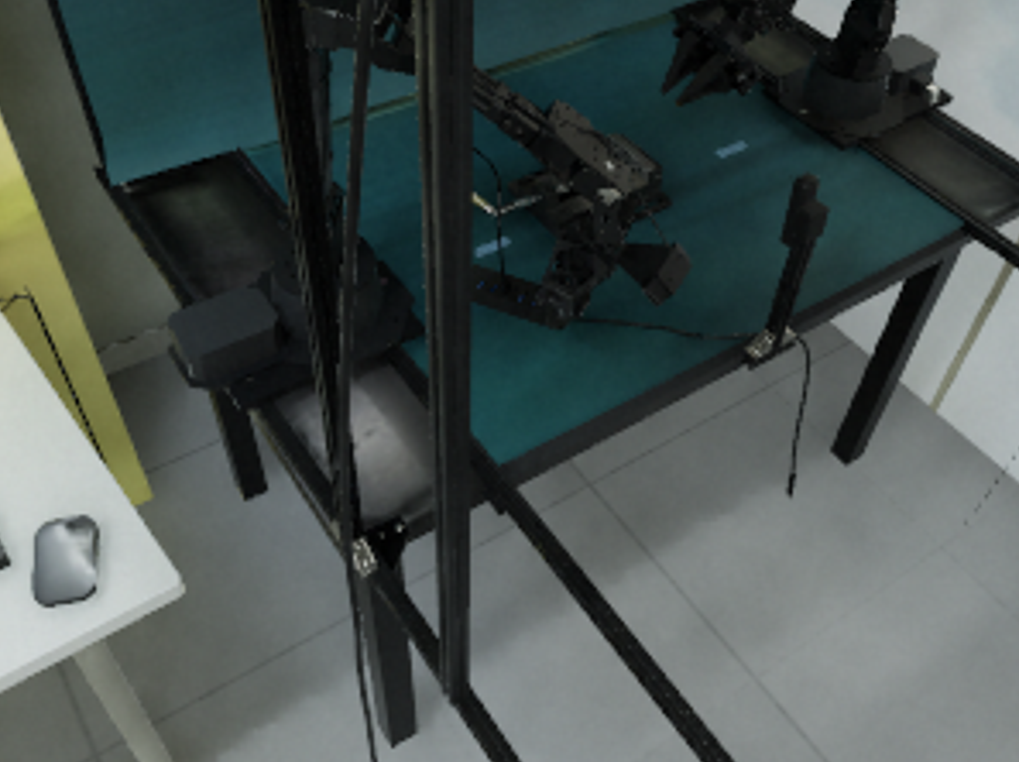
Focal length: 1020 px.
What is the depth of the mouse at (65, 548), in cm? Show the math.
True span ~ 9.0 cm
Edge pixels: (65, 518), (65, 604)
Apparent span = 604 - 518 = 86 px
Distance from the camera = focal length * true span / apparent span = 1020 * 9.0 / 86 = 106.7 cm
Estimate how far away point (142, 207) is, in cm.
144.5
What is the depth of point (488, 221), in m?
1.46
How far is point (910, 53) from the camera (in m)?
1.70
